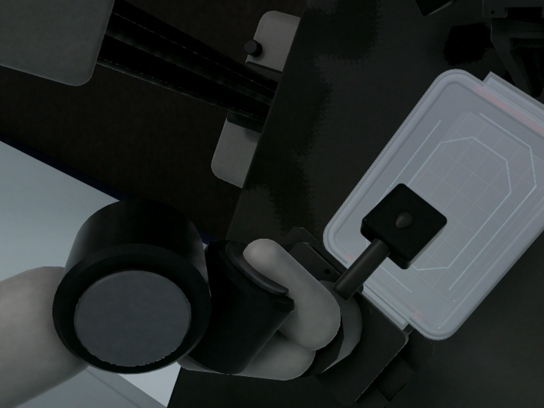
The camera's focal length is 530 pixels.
The estimated depth of point [496, 348] from the camera is 50.3 centimetres.
The distance from the camera to point [363, 30] comes out to 57.3 centimetres.
Point [318, 186] appears at a camera distance of 59.1 centimetres.
The camera is separated from point [91, 343] by 21.9 centimetres.
